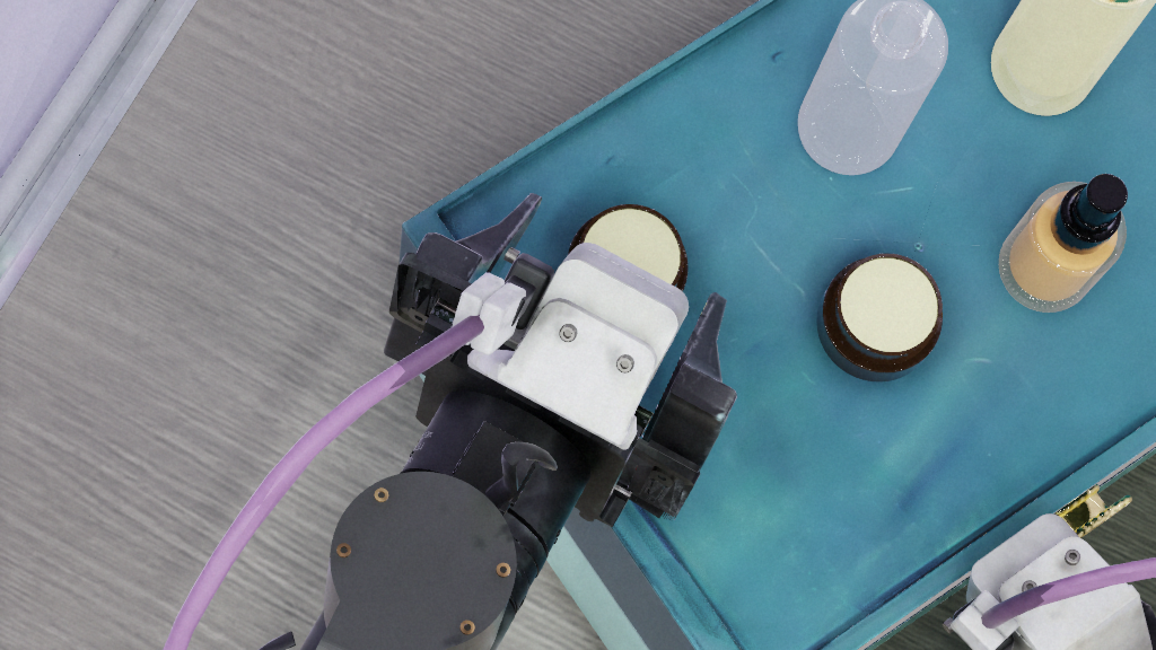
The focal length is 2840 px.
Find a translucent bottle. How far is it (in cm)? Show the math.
Pixel: (870, 97)
Endpoints: (823, 58), (919, 107)
Size in the image = sqrt((919 - 823)^2 + (107 - 58)^2) = 108 px
Physical size ≈ 4.0 cm
Depth = focal length * physical size / size in the image = 2840 * 4.0 / 108 = 105.2 cm
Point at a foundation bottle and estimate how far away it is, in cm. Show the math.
Pixel: (1032, 255)
Endpoints: (1030, 207), (1106, 273)
Size in the image = sqrt((1106 - 1030)^2 + (273 - 207)^2) = 101 px
Physical size ≈ 3.7 cm
Depth = focal length * physical size / size in the image = 2840 * 3.7 / 101 = 104.0 cm
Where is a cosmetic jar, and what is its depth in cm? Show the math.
Pixel: (873, 328)
Endpoints: (834, 363), (927, 270)
Size in the image = sqrt((927 - 834)^2 + (363 - 270)^2) = 132 px
Physical size ≈ 4.9 cm
Depth = focal length * physical size / size in the image = 2840 * 4.9 / 132 = 105.4 cm
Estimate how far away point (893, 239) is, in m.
1.097
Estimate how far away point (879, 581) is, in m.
1.060
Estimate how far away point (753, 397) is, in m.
1.075
